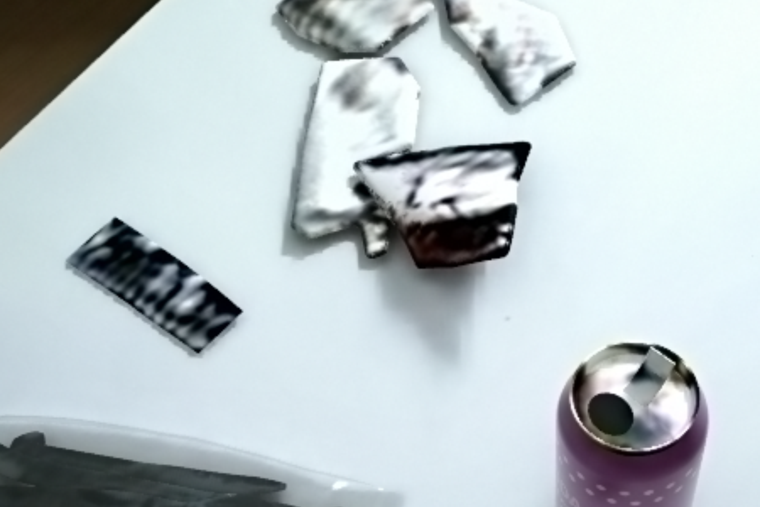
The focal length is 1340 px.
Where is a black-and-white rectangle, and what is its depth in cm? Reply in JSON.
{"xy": [161, 279], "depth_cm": 76.3}
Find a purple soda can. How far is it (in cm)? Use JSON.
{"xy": [603, 458], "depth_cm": 55.7}
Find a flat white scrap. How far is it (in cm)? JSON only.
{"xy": [331, 195], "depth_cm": 77.9}
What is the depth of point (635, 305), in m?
0.733
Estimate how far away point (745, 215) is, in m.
0.758
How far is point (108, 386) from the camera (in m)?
0.733
